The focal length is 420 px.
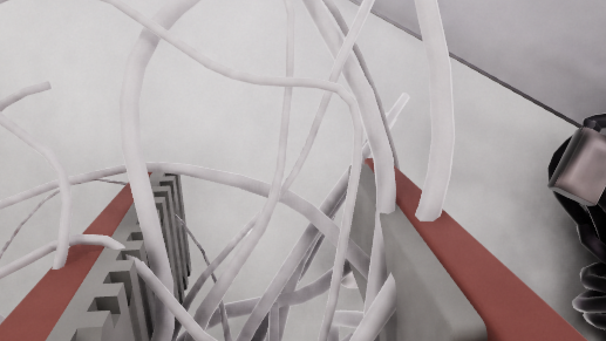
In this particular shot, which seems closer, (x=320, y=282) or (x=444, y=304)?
(x=444, y=304)

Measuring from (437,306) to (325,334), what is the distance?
0.063 ft

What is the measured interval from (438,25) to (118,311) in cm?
5.0

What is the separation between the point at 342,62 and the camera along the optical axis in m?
0.061

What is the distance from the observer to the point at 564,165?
0.095 meters

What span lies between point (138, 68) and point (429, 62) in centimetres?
3.7

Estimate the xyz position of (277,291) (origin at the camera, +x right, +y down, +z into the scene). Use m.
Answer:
(-0.004, 0.019, 0.066)

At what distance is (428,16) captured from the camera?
0.056m

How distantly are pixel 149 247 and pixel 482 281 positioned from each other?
0.035m

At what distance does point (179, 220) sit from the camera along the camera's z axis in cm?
6.4

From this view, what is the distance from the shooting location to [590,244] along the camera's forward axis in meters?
0.105

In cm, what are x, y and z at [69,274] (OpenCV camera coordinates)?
(-2.3, 1.0, 4.1)

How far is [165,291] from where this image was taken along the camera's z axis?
45 mm

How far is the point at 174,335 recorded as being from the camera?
58 mm

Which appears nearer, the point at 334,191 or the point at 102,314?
the point at 102,314

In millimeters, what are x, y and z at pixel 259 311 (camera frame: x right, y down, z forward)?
(-7, 22, 65)

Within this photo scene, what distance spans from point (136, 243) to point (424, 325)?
0.031 m

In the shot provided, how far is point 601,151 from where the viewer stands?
0.094 m

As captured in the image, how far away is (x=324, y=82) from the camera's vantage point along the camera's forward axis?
0.170 feet
